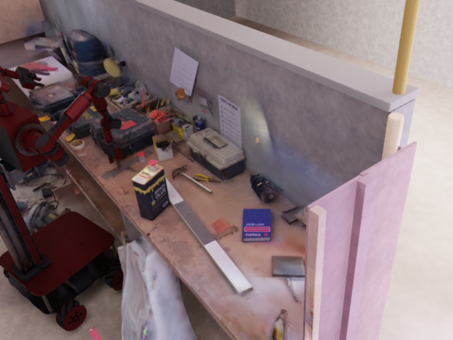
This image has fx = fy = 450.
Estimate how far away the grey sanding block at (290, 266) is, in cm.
204.7
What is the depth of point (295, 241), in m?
2.172
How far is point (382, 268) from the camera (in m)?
1.816
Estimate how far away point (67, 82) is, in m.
3.733
